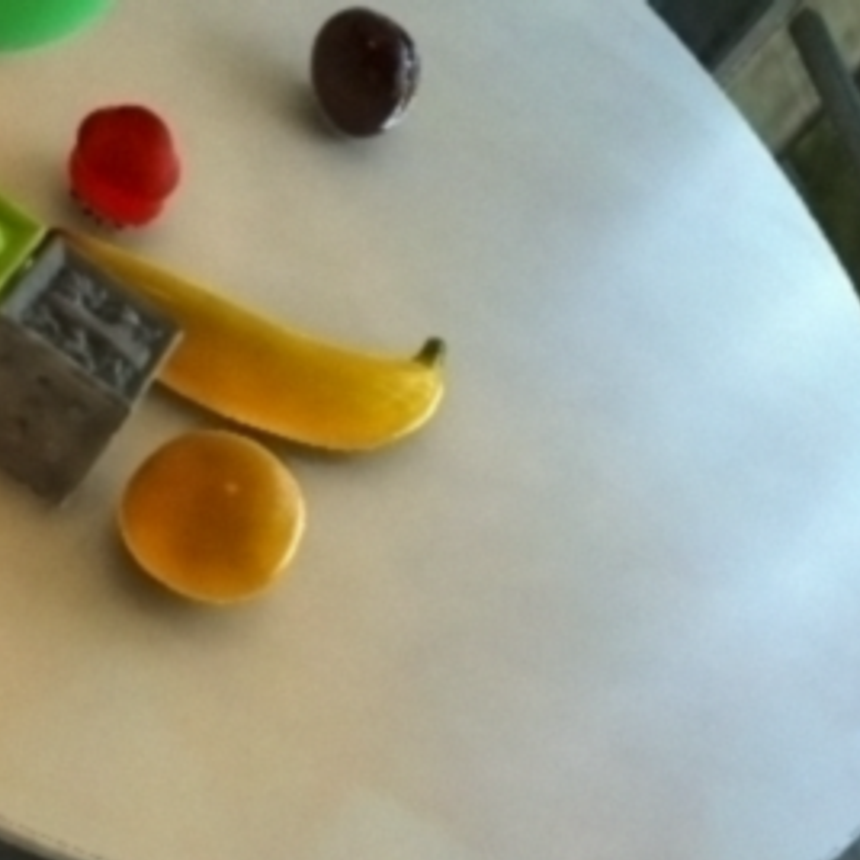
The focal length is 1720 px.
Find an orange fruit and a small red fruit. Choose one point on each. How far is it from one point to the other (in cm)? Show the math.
Orange fruit: at (171, 505), depth ≈ 55.1 cm
Small red fruit: at (110, 178), depth ≈ 66.0 cm
Difference across the image ≈ 13.6 cm
Depth difference = 66.0 − 55.1 = 10.9 cm
Straight-line distance = √(difference across the image² + depth difference²) = √(13.6² + 10.9²) = 17.4 cm
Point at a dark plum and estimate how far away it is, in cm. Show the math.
Position in the image: (373, 75)
Edge pixels: (311, 72), (419, 72)
Apparent size = 419 − 311 = 108 px
True size ≈ 5.1 cm
Distance from the camera = focal length × true size / apparent size = 1720 × 5.1 / 108 = 81.2 cm
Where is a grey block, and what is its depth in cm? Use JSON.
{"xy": [113, 341], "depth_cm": 56.5}
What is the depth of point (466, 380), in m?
0.77
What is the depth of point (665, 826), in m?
0.66
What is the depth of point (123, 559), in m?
0.59
